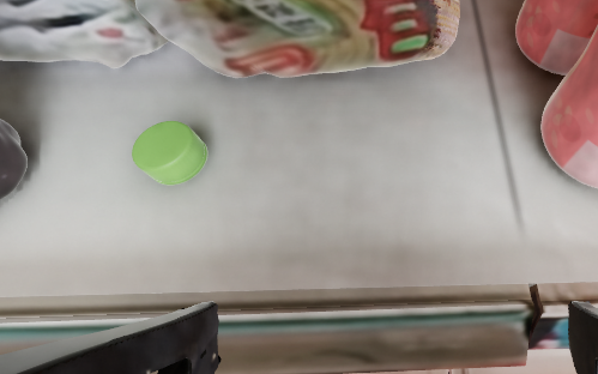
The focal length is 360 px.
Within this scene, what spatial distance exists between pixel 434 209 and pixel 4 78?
279mm

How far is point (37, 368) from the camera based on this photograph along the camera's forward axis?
0.067 meters

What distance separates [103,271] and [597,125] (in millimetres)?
232

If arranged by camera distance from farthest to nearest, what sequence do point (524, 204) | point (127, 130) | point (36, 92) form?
1. point (36, 92)
2. point (127, 130)
3. point (524, 204)

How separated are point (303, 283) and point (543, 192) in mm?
128

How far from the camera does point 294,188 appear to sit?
20.1 cm

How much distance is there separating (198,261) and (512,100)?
19.0 cm

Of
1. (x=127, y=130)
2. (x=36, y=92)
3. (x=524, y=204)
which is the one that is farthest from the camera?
(x=36, y=92)

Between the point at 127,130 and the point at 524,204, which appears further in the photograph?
the point at 127,130

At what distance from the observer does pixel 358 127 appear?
206 mm

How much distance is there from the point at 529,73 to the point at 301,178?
156 millimetres

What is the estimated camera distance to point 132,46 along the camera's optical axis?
0.245 meters

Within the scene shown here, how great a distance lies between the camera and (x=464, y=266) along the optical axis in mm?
164

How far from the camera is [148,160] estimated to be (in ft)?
0.674

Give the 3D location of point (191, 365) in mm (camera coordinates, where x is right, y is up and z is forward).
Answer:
(-20, -37, 100)

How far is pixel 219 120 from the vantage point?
0.230 m

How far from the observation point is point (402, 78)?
21.2 cm

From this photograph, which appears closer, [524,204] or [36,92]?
[524,204]

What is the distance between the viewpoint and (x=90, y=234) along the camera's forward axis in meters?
0.219

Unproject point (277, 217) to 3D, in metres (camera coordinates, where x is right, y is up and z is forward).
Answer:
(-0.006, -0.012, 0.198)

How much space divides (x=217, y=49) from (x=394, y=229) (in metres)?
0.147

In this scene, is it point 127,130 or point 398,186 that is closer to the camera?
point 398,186

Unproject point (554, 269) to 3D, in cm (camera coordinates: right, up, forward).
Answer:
(12.0, -3.9, 15.3)
